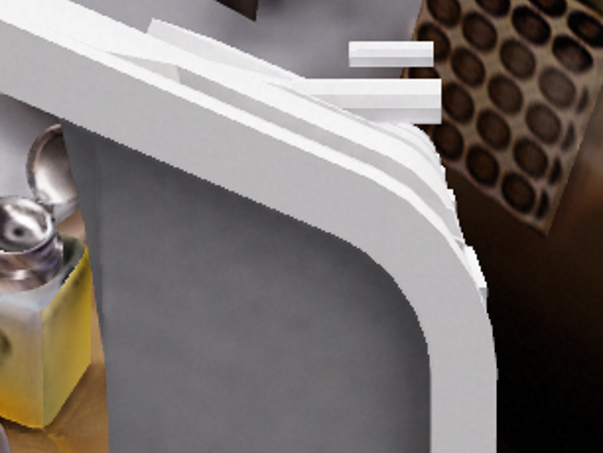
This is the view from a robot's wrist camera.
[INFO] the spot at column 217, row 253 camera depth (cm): 6.3
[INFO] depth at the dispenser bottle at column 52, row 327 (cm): 65.5
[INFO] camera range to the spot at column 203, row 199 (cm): 6.3
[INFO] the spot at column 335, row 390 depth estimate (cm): 6.3
